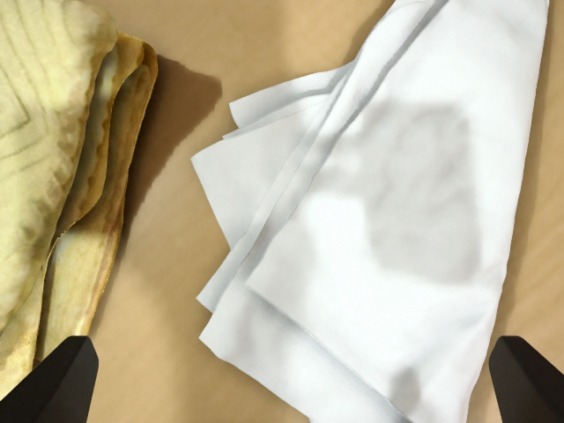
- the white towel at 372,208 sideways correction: Right 1.6 in.
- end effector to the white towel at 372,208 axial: 4.3 in.
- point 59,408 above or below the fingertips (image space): Below.
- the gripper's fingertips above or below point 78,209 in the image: Below.
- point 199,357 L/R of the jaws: Left.
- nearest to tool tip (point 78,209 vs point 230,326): Point 230,326.
